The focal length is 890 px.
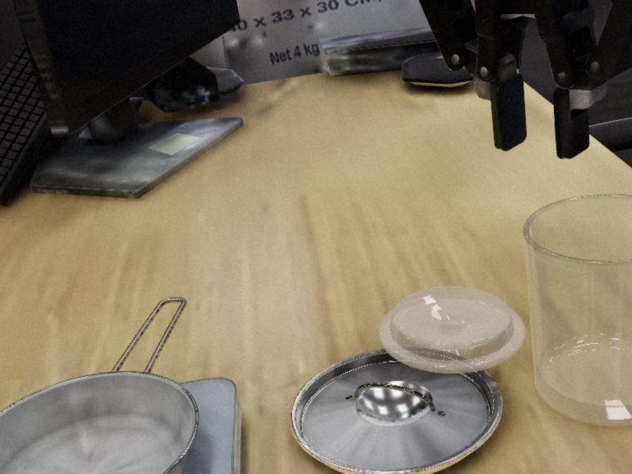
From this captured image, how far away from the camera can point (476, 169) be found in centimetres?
84.1

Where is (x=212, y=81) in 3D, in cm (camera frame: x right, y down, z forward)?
(-13.3, -20.1, 114.1)

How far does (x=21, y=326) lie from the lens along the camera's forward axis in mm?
679

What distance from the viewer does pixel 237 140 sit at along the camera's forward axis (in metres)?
1.031

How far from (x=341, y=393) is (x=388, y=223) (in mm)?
258

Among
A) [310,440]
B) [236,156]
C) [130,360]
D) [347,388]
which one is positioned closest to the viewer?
[310,440]

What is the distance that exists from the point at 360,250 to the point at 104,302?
20.7 centimetres

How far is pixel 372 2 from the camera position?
1343mm

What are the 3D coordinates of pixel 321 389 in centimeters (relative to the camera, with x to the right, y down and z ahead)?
(0.3, 9.3, 53.9)

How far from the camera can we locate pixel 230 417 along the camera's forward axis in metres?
0.484

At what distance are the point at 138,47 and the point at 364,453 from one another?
24.00 inches

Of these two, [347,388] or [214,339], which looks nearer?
[347,388]

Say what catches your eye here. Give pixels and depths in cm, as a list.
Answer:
- small steel pan (111,425): 49.0 cm
- black monitor (131,36): 93.3 cm
- clear lid (418,325): 54.4 cm

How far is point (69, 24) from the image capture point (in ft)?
2.711

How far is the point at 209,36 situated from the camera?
1.118 meters

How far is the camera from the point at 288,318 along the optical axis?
24.84 inches

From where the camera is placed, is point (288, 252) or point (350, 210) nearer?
point (288, 252)

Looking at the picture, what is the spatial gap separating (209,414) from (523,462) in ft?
0.559
